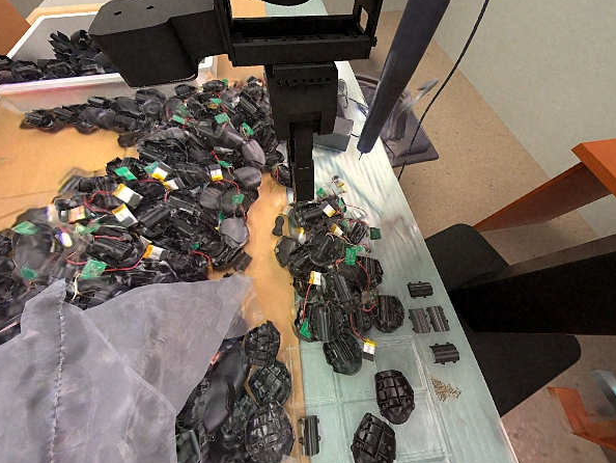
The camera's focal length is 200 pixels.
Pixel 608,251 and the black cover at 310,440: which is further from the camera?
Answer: Between pixel 608,251 and the black cover at 310,440, the one lying at greater depth is pixel 608,251.
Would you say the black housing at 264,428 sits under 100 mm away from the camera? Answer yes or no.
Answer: No
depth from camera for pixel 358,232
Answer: From the viewpoint of this photo, pixel 358,232 is 397 mm away.
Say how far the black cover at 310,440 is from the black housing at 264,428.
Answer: Measured point to point, the black cover at 310,440 and the black housing at 264,428 are 64 mm apart.
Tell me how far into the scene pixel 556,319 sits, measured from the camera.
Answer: The distance between the lens and pixel 556,319 is 471 mm.
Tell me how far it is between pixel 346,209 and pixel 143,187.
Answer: The real-world distance between pixel 346,209 and pixel 143,187 is approximately 363 mm.
